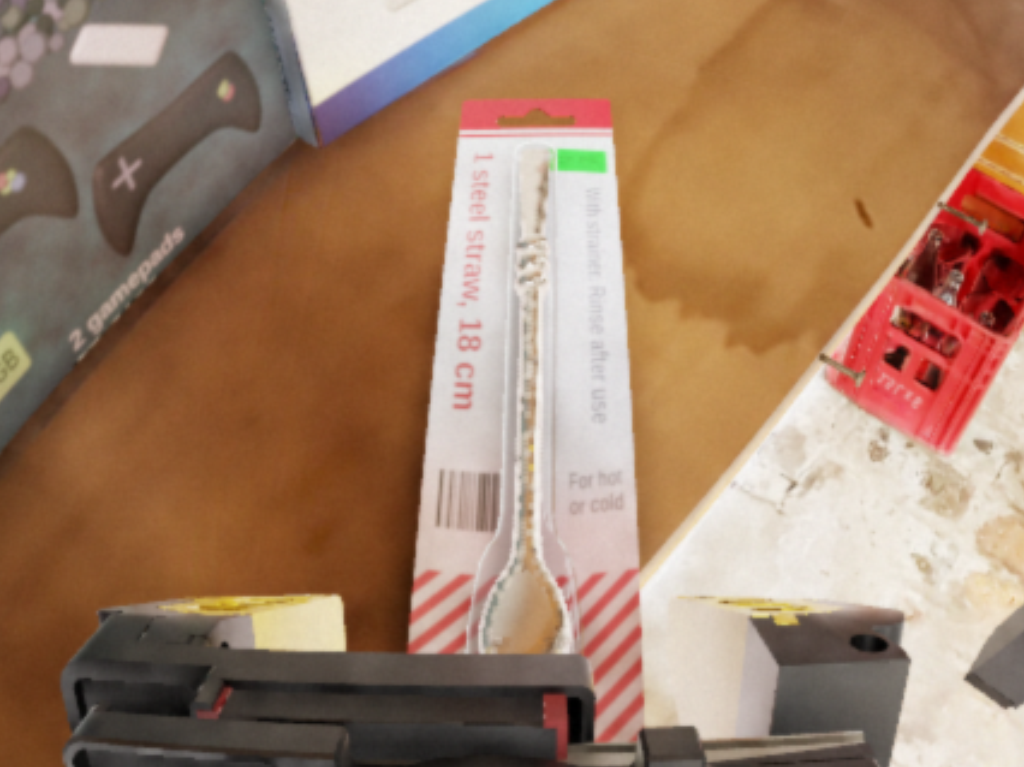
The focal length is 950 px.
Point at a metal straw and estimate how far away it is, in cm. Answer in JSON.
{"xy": [570, 551], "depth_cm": 23.5}
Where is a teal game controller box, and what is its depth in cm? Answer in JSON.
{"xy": [63, 85], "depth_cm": 21.7}
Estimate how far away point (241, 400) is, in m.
0.262
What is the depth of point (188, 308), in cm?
28.0
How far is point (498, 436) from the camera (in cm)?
25.3
